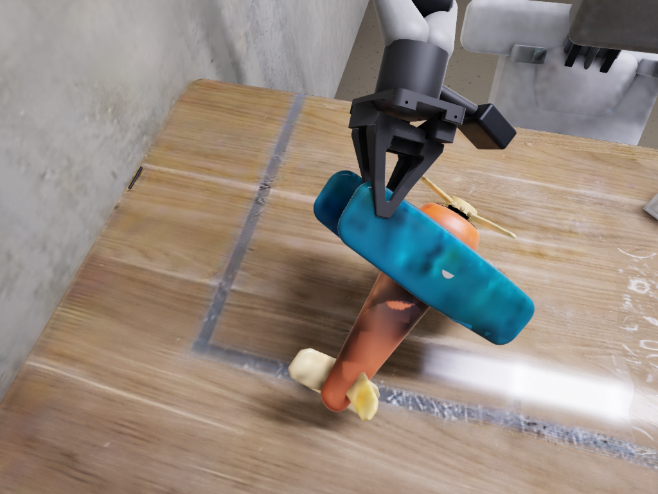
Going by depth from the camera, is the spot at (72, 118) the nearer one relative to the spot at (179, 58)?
yes

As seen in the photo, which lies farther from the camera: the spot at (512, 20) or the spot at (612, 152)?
spot at (512, 20)

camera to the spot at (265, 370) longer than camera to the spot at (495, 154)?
no

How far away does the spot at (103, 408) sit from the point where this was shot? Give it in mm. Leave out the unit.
580

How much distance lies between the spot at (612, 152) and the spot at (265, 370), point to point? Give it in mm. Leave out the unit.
636

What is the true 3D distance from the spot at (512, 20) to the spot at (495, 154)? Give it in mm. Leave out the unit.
365

